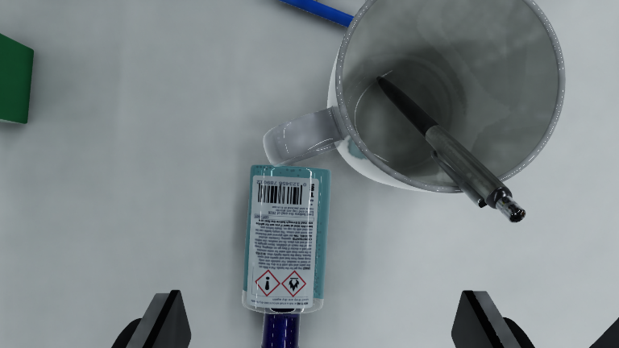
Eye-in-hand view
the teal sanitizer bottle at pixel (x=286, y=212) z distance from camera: 19.4 cm
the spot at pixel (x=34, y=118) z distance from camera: 21.9 cm
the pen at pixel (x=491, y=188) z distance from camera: 11.8 cm
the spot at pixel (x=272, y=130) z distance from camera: 14.9 cm
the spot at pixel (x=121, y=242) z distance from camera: 22.1 cm
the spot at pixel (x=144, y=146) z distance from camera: 22.2 cm
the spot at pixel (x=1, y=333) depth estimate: 21.7 cm
